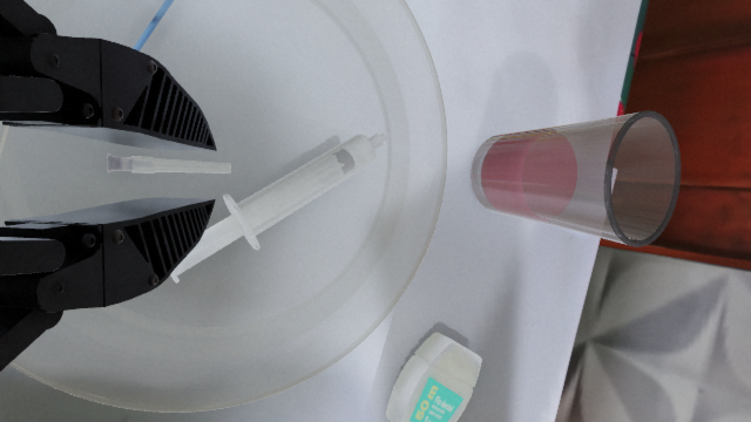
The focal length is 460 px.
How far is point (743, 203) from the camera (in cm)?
37.1
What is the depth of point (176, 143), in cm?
15.2
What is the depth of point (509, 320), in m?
0.338
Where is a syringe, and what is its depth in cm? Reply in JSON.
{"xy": [256, 209], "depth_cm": 20.3}
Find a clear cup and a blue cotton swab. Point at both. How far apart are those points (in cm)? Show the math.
Clear cup: pixel (545, 175), depth ≈ 24.4 cm
Blue cotton swab: pixel (150, 28), depth ≈ 18.4 cm
Difference across the image ≈ 18.9 cm
Depth difference = 24.4 - 18.4 = 6.0 cm
Straight-line distance = sqrt(difference across the image^2 + depth difference^2) = sqrt(18.9^2 + 6.0^2) = 19.8 cm
